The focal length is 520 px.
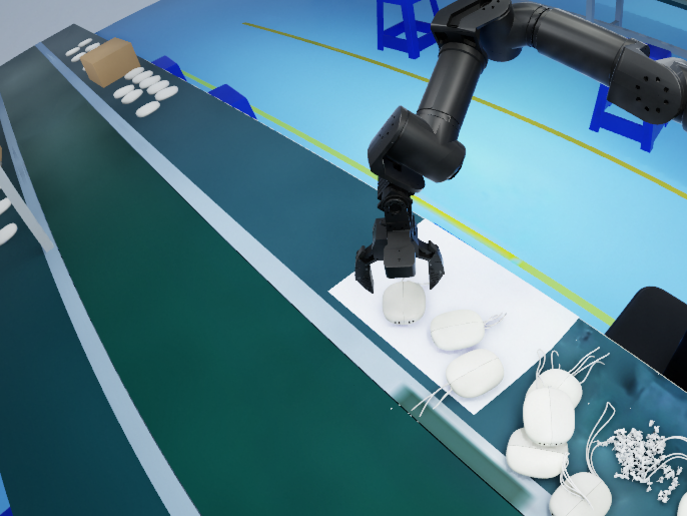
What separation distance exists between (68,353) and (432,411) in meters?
0.86

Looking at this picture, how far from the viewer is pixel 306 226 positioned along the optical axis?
127.4 cm

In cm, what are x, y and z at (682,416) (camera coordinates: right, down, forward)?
(59.9, 27.6, 76.0)

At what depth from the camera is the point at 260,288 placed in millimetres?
1157

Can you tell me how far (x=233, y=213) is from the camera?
1366 mm

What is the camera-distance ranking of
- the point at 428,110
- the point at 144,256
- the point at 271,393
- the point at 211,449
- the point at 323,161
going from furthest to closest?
the point at 323,161 > the point at 144,256 > the point at 271,393 > the point at 211,449 > the point at 428,110

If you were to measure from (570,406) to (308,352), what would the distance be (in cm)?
50.2

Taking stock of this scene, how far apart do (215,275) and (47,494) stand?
63.3cm

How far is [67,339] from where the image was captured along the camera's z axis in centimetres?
116.1

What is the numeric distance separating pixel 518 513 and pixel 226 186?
1.13 m

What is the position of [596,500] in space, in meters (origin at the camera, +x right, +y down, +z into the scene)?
(0.391, 0.372, 0.682)

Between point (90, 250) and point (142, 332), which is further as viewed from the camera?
point (90, 250)

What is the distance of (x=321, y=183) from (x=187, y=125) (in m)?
0.69

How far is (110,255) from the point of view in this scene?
52.93 inches

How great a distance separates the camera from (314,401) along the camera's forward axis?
93.5 cm

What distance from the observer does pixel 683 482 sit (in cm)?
68.1

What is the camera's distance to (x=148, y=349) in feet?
3.58

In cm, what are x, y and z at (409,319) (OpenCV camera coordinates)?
(12.7, 11.8, 100.0)

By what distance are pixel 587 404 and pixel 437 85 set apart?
0.60 m

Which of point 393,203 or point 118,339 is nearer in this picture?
point 393,203

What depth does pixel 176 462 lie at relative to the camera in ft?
2.91

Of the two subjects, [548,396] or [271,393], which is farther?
[271,393]

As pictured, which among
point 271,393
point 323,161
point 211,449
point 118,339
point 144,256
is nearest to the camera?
point 211,449
